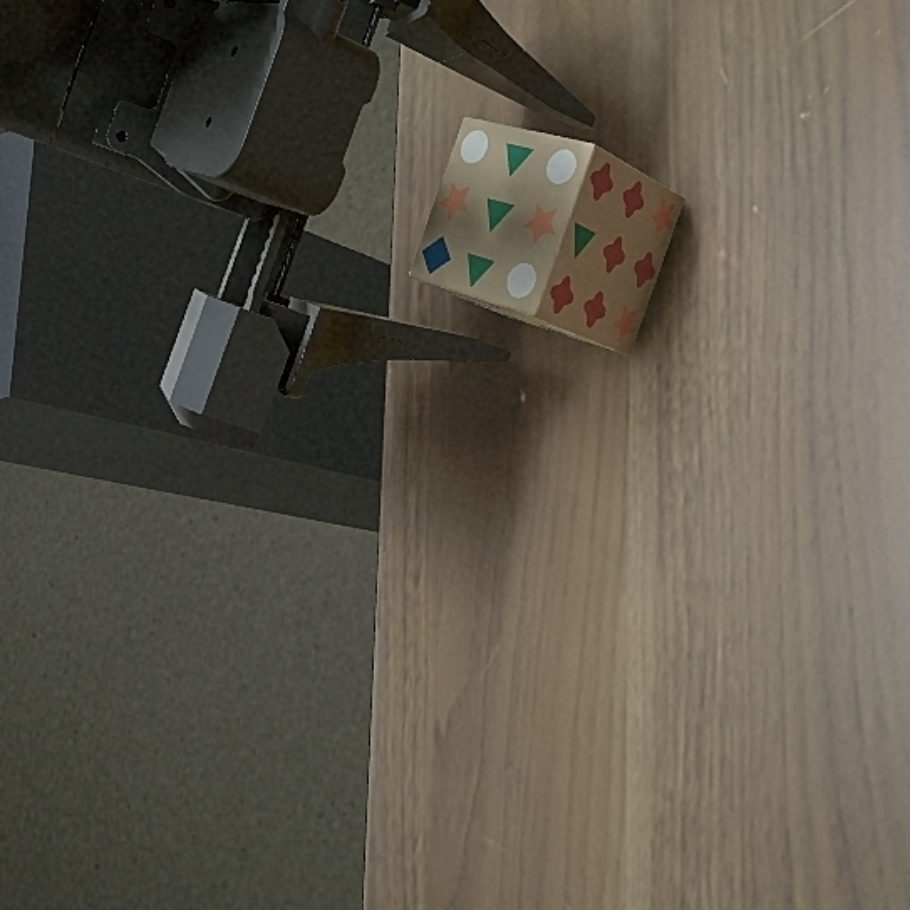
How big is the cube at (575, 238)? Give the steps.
True size ≈ 7.8 cm
Edges: (438, 191), (660, 268)
Size in the image = √((660 - 438)² + (268 - 191)²) = 235 px
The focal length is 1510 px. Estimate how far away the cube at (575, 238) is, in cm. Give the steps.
Distance = focal length × true size / size in the image = 1510 × 7.8 / 235 = 50.1 cm
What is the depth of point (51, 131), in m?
0.438
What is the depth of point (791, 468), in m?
0.467
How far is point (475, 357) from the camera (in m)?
0.490
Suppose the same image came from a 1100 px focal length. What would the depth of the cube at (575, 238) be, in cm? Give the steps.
Distance = focal length × true size / size in the image = 1100 × 7.8 / 235 = 36.5 cm
